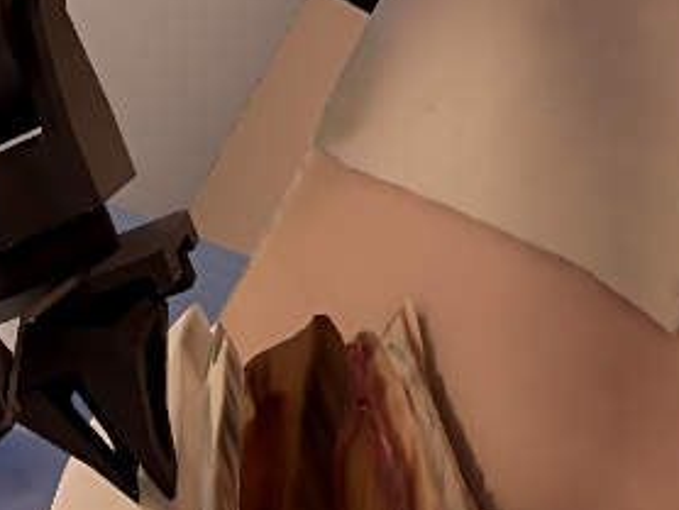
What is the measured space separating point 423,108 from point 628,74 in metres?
0.18

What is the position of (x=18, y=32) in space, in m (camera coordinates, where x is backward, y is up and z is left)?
(-0.243, 0.075, 0.105)

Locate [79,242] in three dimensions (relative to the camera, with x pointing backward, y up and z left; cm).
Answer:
(-26.4, 0.6, 8.9)

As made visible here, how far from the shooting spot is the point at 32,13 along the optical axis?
244 mm

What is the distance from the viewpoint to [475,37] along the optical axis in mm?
498

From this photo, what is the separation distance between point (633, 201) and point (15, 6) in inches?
10.35

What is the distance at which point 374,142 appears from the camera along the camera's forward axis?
0.58 metres

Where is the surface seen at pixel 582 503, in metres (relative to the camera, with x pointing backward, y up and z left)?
(-0.309, -0.102, -0.100)

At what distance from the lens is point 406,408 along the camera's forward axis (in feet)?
1.28

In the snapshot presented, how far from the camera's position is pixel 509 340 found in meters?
0.39

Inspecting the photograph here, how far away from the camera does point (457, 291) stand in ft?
1.46

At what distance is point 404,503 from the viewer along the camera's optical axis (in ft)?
1.18

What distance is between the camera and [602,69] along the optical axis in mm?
387

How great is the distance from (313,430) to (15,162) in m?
0.19

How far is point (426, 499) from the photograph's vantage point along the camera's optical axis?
1.146ft
